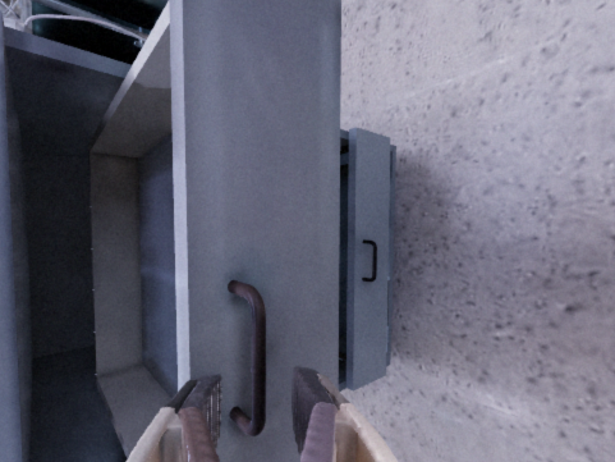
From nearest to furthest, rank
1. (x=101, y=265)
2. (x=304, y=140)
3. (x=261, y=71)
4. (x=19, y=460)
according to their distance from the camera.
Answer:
1. (x=261, y=71)
2. (x=304, y=140)
3. (x=19, y=460)
4. (x=101, y=265)

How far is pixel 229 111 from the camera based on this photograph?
0.178 m

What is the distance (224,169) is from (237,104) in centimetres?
4.3

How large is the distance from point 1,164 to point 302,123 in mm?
302

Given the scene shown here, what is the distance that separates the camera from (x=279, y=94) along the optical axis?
0.208 meters

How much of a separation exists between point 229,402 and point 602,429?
77.6cm

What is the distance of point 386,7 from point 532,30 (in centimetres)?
38.3

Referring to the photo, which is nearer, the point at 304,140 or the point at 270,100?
the point at 270,100

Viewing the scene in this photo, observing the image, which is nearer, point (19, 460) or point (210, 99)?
point (210, 99)

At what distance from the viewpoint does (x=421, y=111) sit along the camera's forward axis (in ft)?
2.803

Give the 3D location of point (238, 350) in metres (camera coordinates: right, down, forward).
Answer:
(-0.049, 0.079, 0.185)

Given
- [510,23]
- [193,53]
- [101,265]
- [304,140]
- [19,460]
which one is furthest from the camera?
[510,23]

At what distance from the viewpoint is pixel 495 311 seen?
750 millimetres

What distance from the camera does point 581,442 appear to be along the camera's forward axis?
2.177 ft

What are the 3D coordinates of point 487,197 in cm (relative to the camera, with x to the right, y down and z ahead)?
(37.9, -7.1, 76.0)

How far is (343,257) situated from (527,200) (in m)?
0.403

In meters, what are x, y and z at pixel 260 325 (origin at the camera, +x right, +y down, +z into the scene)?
(-0.030, 0.053, 0.160)

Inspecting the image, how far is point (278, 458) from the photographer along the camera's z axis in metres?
0.214

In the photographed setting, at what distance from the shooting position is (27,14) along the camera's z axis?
719 mm

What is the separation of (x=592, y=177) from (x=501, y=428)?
0.548 meters

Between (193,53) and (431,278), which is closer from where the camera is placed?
(193,53)

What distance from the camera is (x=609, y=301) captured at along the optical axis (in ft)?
2.112

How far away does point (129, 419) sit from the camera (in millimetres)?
426
